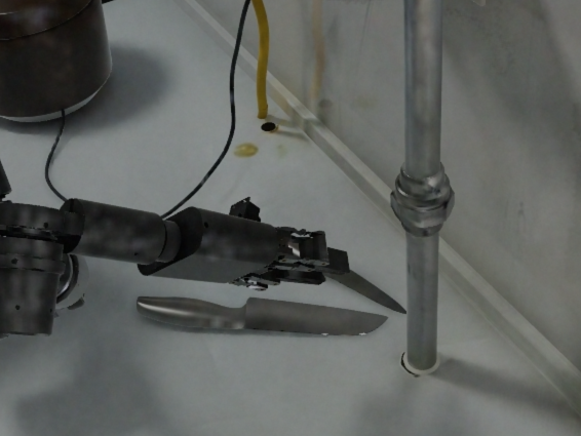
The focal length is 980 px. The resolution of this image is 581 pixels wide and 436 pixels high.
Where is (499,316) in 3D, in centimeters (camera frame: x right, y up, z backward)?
(23.8, -11.2, -111.7)

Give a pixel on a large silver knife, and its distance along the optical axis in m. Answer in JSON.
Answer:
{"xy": [270, 315], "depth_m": 1.169}

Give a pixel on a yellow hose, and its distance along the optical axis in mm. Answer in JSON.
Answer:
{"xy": [257, 4], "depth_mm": 1296}

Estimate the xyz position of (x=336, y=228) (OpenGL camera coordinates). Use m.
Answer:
(0.060, -0.013, -1.282)

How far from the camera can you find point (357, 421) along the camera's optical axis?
1.057 m

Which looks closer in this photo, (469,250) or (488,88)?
(488,88)

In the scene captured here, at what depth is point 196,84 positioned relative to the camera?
1.553 metres

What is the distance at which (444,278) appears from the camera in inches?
47.25

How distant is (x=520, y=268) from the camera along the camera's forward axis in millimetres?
1064

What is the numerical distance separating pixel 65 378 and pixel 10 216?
1.355 feet

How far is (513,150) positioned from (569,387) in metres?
0.263

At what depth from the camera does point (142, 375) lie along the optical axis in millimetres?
1128

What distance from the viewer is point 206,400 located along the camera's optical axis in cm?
109.4

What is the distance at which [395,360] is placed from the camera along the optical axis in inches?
43.82

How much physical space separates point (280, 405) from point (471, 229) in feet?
0.969

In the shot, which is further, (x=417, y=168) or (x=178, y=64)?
(x=178, y=64)

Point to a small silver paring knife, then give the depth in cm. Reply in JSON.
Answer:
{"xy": [391, 304], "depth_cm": 117.2}

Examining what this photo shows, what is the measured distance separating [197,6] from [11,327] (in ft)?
3.343

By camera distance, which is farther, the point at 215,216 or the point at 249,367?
the point at 249,367

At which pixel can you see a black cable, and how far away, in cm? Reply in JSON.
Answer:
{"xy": [214, 167], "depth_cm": 116.5}

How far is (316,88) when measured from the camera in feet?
4.488

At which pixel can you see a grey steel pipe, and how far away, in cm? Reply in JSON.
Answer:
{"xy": [417, 213], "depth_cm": 92.5}
